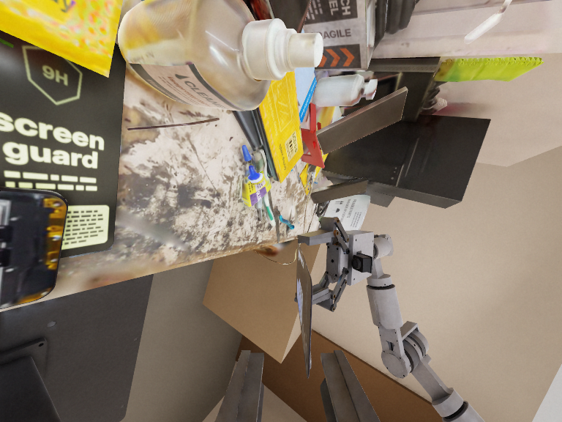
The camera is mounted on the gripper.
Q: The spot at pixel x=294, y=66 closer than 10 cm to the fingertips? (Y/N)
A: N
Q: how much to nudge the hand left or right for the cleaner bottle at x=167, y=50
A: Just about 6.9 cm left.
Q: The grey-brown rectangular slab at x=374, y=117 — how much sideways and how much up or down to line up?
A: Jog 16.0 cm right and 24.7 cm up.
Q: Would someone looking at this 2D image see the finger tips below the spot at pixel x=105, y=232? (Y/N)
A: Y.
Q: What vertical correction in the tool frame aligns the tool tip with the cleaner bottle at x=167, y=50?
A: Move 17.6 cm up.
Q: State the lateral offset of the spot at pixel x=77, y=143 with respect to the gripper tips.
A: 13.9 cm left, roughly.
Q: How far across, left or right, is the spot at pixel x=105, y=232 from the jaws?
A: 14.6 cm left, more or less.
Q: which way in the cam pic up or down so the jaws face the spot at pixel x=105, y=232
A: Up from the camera's view.
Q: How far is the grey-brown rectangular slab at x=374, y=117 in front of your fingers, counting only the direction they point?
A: Approximately 24.6 cm.
